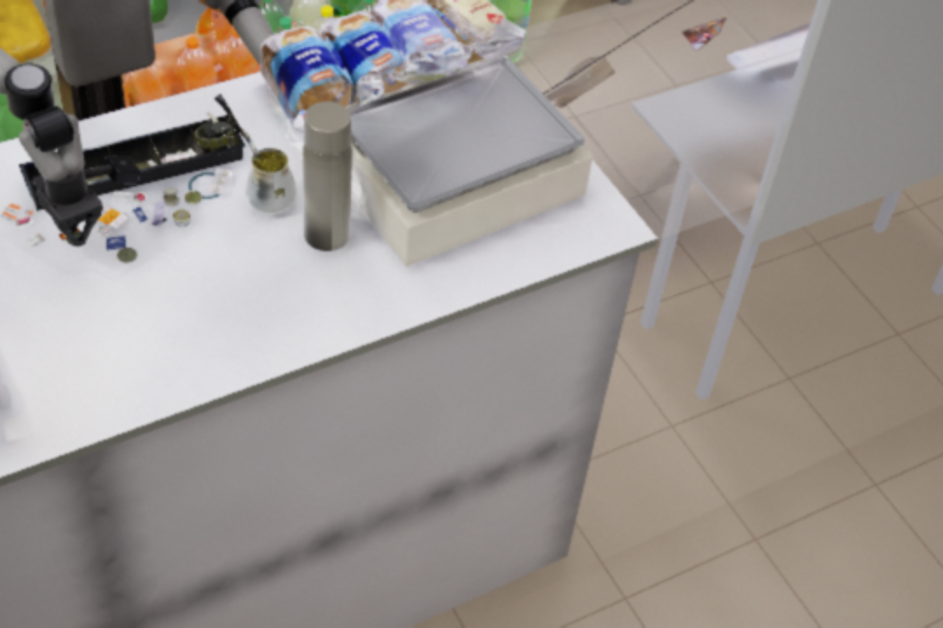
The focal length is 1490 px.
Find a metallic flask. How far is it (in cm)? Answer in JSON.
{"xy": [327, 189], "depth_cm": 222.5}
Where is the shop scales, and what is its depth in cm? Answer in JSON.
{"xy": [460, 215], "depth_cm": 230.5}
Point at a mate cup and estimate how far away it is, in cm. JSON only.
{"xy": [268, 189], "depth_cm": 232.6}
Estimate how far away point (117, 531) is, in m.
2.27
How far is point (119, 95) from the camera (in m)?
2.89
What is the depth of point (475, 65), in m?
2.54
